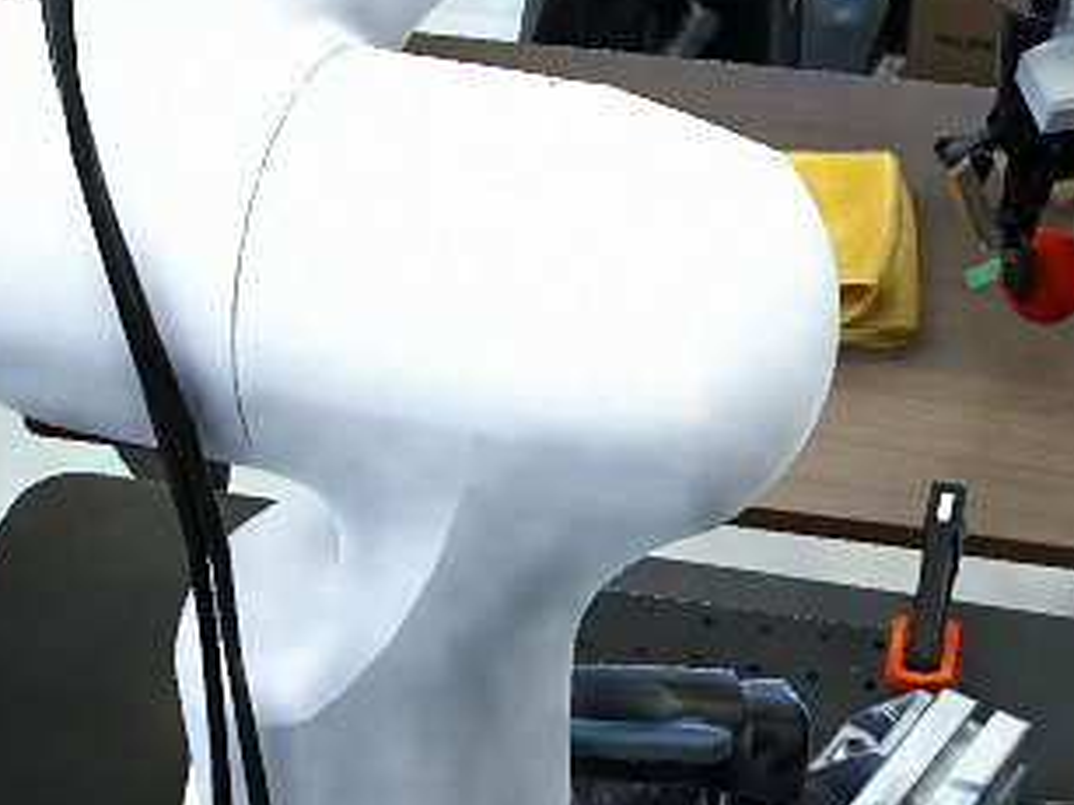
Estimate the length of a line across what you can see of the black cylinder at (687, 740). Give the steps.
True size: about 4.7 cm
Edge pixels: (683, 787), (695, 668)
Apparent size = sqrt((695 - 683)^2 + (787 - 668)^2) = 120 px
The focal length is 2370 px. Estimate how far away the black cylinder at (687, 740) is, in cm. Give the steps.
Distance = focal length * true size / apparent size = 2370 * 4.7 / 120 = 92.8 cm
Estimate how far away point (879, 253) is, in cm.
132.8
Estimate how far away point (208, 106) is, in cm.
55.1
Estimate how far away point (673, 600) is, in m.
1.054
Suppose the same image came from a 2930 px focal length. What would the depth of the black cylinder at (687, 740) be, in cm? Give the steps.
Distance = focal length * true size / apparent size = 2930 * 4.7 / 120 = 114.8 cm
